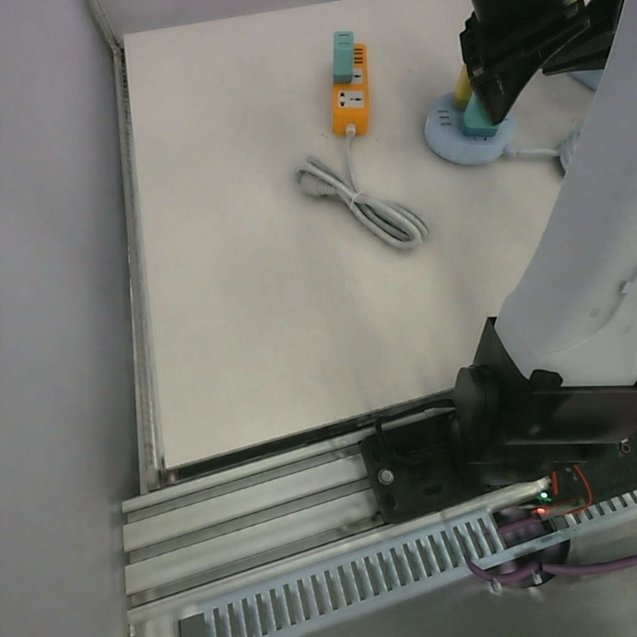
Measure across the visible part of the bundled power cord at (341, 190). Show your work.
Physical span ≈ 17.0 cm
Opposite edges: (296, 164), (422, 237)
Span in pixels = √((422 − 296)² + (237 − 164)²) = 146 px
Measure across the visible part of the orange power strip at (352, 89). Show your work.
Physical span ≈ 4.9 cm
Opposite edges: (332, 89), (368, 90)
Span in pixels = √((368 − 332)² + (90 − 89)²) = 36 px
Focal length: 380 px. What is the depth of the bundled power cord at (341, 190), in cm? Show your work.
Distance = focal length × physical span / span in pixels = 380 × 17.0 / 146 = 44.2 cm
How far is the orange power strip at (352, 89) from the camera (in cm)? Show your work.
Distance = focal length × physical span / span in pixels = 380 × 4.9 / 36 = 51.7 cm
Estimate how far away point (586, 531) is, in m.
0.306
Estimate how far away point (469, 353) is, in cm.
37.7
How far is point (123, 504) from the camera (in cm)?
32.2
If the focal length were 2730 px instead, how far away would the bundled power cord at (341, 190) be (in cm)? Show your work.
Distance = focal length × physical span / span in pixels = 2730 × 17.0 / 146 = 317.9 cm
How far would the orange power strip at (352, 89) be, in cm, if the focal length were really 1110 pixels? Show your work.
Distance = focal length × physical span / span in pixels = 1110 × 4.9 / 36 = 151.1 cm
